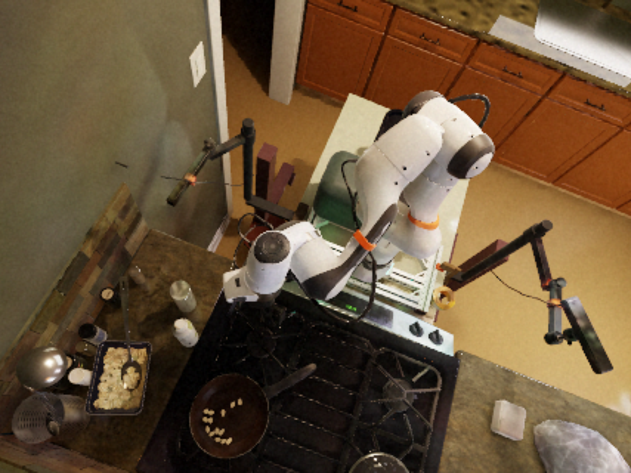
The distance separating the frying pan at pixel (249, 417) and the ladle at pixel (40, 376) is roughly 502 mm.
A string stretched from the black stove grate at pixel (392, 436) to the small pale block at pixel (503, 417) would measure 345 mm.
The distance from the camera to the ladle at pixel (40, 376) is 876 mm.
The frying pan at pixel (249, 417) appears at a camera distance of 1113 mm.
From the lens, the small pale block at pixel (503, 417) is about 1226 mm away.
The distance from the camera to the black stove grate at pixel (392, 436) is 1172 mm.
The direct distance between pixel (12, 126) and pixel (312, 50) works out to 2044 mm.
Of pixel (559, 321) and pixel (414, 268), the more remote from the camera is pixel (414, 268).
